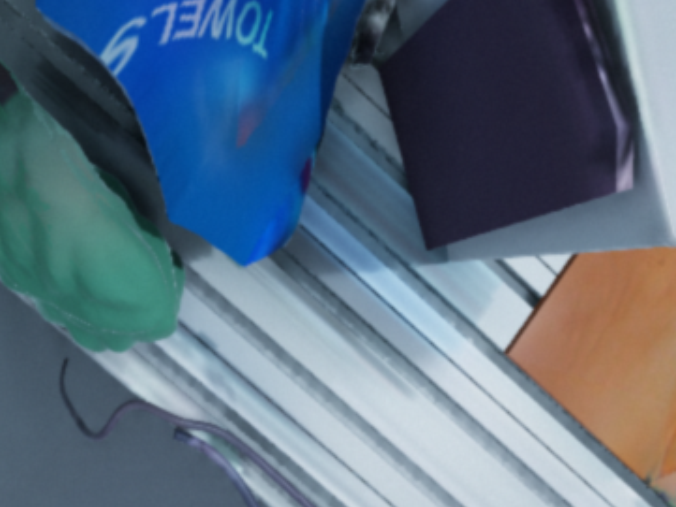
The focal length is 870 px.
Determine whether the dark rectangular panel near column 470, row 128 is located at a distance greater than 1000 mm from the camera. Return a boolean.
false
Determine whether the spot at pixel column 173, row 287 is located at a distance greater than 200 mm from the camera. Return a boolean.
true
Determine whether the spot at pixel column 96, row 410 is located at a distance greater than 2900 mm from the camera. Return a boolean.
false
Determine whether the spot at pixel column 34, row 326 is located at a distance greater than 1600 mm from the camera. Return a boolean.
false
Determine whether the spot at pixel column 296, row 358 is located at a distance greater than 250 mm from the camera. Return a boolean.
true
